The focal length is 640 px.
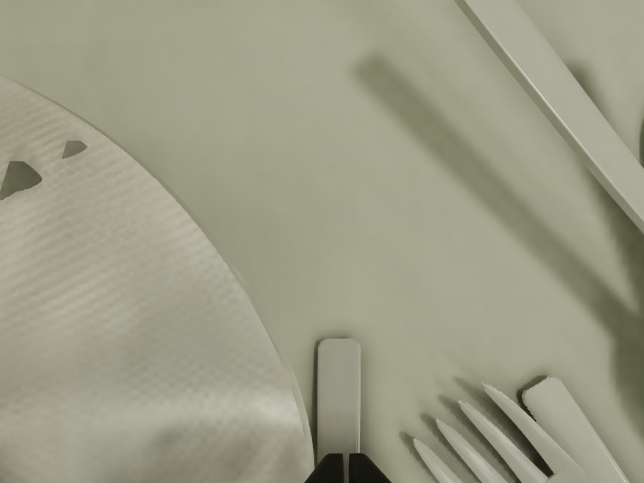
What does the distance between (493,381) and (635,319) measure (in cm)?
3.6

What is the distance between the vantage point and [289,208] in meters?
0.150

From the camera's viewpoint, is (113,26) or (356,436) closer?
(356,436)

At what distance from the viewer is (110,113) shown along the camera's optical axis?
0.509 feet

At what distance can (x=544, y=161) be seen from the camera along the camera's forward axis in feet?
0.496

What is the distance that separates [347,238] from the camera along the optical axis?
0.489ft

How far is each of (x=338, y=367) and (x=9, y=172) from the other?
77mm

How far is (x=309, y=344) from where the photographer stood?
0.476 feet

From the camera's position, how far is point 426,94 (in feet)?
0.507

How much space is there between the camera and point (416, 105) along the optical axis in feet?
0.505

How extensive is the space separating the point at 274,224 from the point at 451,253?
1.65 inches

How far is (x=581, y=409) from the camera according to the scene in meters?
0.142

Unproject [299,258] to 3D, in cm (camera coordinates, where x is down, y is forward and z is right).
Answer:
(0.4, 14.8, -0.5)

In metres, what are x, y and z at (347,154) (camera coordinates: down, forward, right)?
(-0.021, 0.152, 0.006)

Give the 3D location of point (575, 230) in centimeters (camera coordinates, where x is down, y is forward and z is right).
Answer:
(-0.3, 14.8, 6.0)

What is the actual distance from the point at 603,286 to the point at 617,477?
0.042 m

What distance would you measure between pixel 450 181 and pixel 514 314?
34mm

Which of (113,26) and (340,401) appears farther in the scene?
(113,26)

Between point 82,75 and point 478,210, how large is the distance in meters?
0.101

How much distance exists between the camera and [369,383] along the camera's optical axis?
143mm
